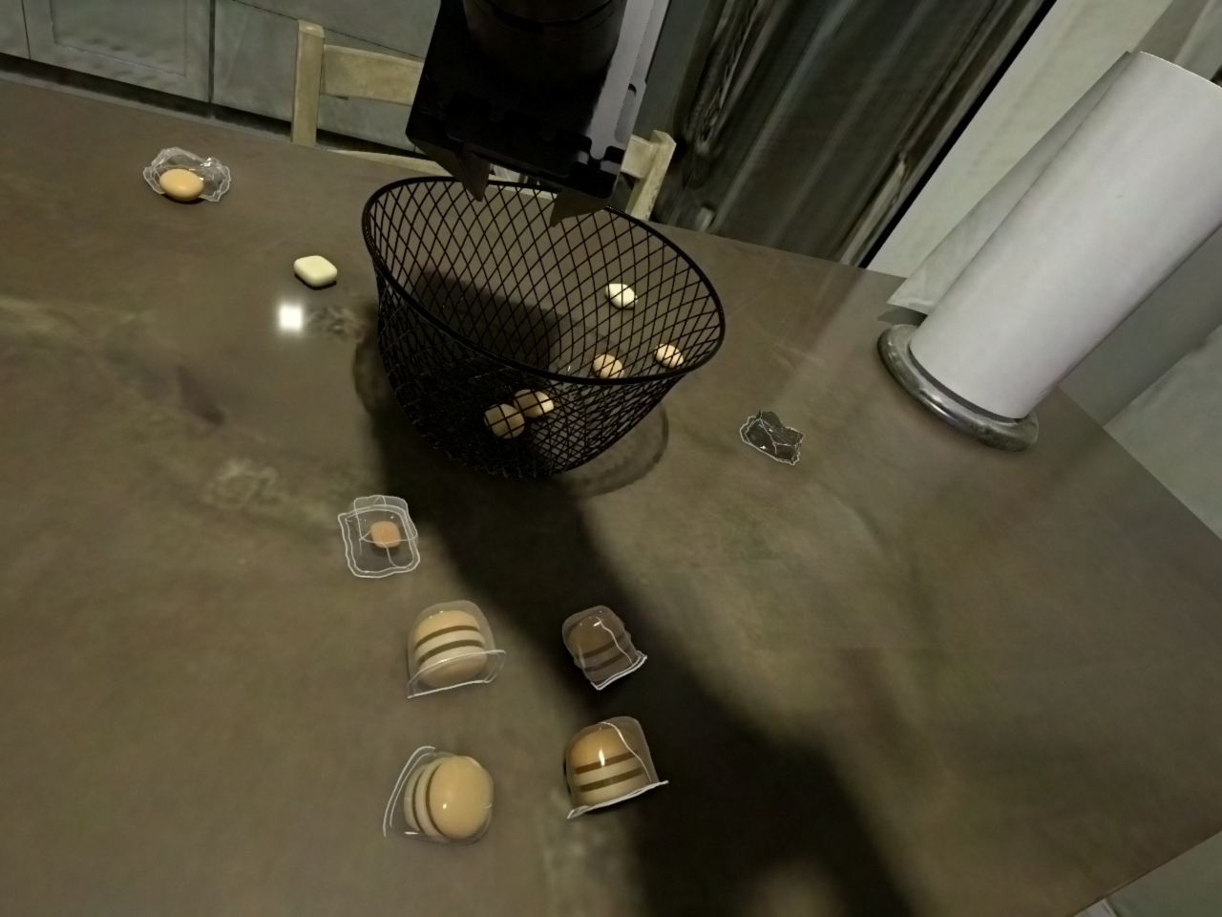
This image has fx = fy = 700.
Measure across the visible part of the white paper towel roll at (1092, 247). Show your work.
Actual size ~ 16.9 cm
Opposite edges: (1011, 168), (1146, 300)
Size in the image = sqrt((1146 - 1011)**2 + (300 - 168)**2) = 189 px
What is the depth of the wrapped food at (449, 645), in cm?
28.2
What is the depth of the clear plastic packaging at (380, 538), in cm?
32.4
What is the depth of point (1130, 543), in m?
0.644
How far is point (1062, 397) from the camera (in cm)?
84.8
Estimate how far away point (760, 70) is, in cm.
113.3
